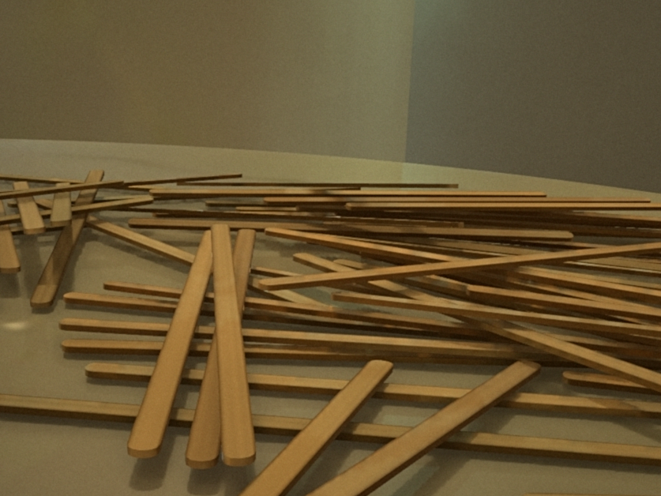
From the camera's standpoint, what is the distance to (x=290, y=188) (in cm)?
38.1

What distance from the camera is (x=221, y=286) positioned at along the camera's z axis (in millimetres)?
222

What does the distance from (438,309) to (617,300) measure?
1.88 inches

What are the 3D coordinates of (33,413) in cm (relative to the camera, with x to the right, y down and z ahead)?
(-5.1, 2.8, 17.2)

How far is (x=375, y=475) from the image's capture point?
14.1 centimetres

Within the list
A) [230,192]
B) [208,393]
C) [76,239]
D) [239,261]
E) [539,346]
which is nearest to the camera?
[208,393]

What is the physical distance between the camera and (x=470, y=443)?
16.6 cm

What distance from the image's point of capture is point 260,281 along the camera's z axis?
8.34 inches

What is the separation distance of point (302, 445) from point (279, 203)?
0.545ft

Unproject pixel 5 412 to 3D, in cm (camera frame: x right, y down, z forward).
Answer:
(-5.6, 2.8, 17.2)

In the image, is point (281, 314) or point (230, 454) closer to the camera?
point (230, 454)

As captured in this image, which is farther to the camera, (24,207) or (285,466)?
(24,207)

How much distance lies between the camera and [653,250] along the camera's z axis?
0.861 ft

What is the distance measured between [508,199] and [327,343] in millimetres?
143

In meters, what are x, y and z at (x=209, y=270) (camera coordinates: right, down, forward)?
(-0.029, 0.005, 0.241)

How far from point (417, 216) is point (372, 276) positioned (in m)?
0.108

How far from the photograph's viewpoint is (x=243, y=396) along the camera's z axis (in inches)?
6.56

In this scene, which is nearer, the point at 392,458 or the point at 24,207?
the point at 392,458

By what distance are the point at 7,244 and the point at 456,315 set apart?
12.3cm

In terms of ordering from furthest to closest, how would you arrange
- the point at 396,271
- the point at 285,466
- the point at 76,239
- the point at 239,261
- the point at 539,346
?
the point at 76,239 > the point at 239,261 > the point at 396,271 > the point at 539,346 > the point at 285,466

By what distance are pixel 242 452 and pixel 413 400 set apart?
48 millimetres

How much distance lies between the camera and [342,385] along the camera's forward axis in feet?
0.620

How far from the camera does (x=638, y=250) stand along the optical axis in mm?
260
